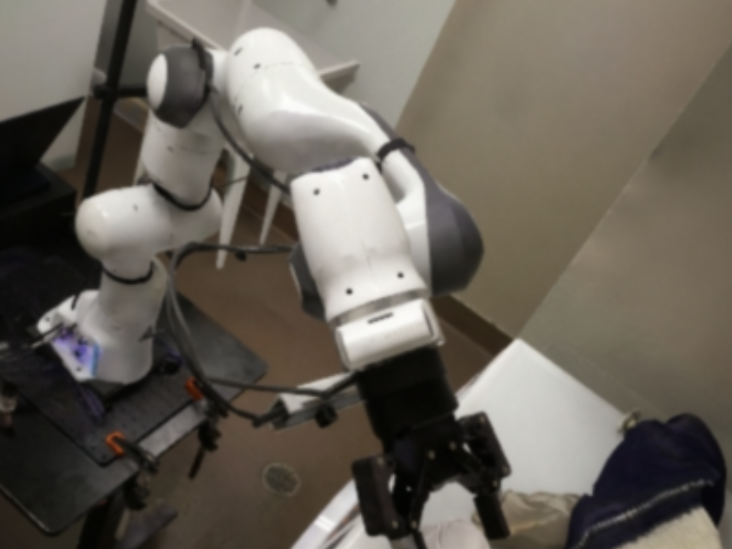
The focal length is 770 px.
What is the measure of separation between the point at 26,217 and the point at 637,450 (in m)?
1.26

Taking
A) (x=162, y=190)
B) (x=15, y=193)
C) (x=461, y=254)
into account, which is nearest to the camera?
(x=461, y=254)

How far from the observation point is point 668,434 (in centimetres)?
114.8

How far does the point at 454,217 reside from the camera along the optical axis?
2.323 feet

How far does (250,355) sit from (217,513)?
77.4 centimetres

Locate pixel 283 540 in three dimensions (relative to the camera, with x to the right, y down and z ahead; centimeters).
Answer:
(-24.3, 78.0, 222.1)

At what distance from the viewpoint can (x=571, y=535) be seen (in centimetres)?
100.7

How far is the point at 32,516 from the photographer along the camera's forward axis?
46.84 inches

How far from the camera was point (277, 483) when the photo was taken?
2.37 meters

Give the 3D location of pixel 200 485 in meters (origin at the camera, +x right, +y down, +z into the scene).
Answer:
(-0.492, 0.628, 2.251)

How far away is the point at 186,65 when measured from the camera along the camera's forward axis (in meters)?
0.93

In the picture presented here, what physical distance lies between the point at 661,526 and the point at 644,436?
0.18 meters

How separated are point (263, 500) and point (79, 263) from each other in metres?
1.00

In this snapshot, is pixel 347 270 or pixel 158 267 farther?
pixel 158 267

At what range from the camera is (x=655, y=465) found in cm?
109.6

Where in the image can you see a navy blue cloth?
[635, 522]

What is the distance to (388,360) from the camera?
611 millimetres

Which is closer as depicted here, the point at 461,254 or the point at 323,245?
the point at 323,245
